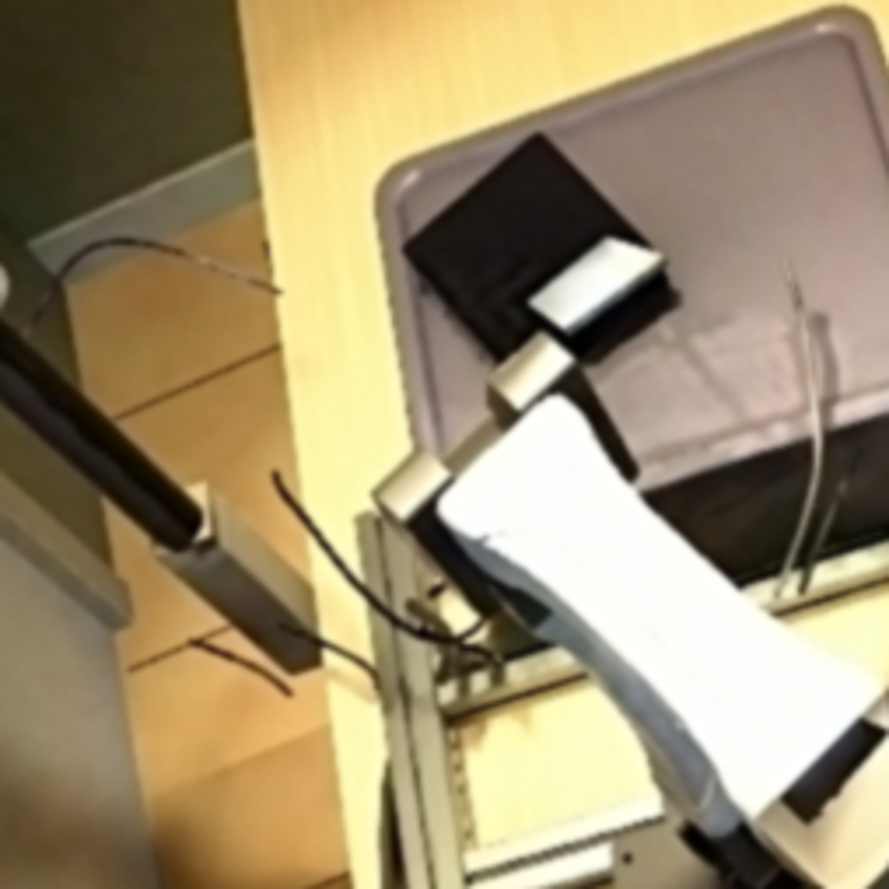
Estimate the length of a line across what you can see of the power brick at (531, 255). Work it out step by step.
Actual size ~ 13.1 cm
Endpoints: (471, 185), (603, 339)
Size in the image = sqrt((603 - 471)**2 + (339 - 185)**2) = 203 px
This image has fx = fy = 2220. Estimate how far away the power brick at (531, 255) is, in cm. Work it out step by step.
Distance = focal length * actual size / size in the image = 2220 * 13.1 / 203 = 143.3 cm
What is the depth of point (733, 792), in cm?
76.1
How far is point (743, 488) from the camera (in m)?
1.346
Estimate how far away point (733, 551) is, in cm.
141.3
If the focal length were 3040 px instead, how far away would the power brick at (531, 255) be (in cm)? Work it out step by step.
Distance = focal length * actual size / size in the image = 3040 * 13.1 / 203 = 196.2 cm
